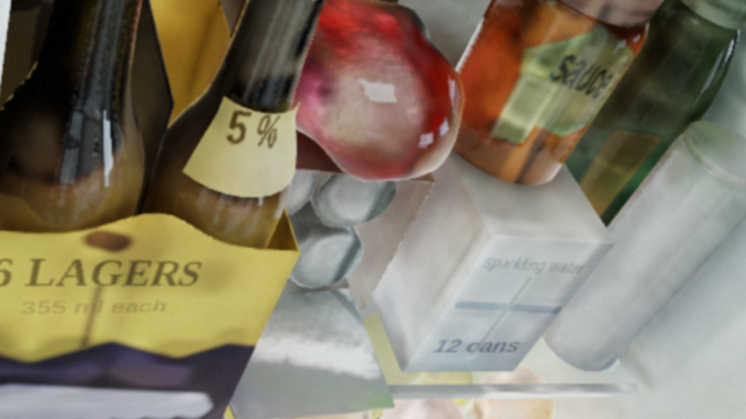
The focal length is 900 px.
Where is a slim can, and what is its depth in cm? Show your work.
Pixel: (690, 203)
Edge pixels: (558, 357), (745, 138)
Size in the image = √((745 - 558)² + (357 - 138)²) = 288 px
Physical size ≈ 16.8 cm
Distance = focal length · physical size / size in the image = 900 · 16.8 / 288 = 52.5 cm
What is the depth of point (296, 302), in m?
0.517
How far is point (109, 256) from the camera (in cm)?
33.6
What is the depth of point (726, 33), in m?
0.493
